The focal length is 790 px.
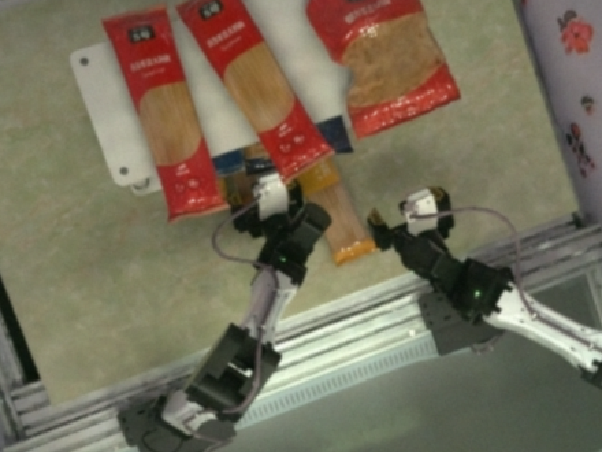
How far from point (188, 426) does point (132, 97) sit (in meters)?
0.529

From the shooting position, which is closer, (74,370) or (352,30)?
(352,30)

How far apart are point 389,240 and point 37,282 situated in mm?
648

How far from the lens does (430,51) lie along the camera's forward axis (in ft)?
3.721

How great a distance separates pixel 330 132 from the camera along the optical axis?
4.613ft

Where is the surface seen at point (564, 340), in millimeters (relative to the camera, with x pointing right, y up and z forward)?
(407, -176, 1194)

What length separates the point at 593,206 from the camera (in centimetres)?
160.0

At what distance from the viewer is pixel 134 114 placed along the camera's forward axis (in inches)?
44.97

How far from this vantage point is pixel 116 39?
111.8 cm

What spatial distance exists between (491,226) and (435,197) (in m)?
0.252

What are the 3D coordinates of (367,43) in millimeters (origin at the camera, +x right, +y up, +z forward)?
(96, 263, 1134)

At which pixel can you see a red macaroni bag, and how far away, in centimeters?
(398, 70), 113.3 centimeters

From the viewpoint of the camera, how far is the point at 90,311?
1469 mm

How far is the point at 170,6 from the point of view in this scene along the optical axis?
1.480 meters

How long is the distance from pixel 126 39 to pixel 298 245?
43.4 cm

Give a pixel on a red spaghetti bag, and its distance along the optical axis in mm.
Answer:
[227, 48], 1124 mm

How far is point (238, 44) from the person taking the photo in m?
1.126

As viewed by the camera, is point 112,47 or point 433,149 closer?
point 112,47

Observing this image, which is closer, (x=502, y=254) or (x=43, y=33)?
(x=43, y=33)
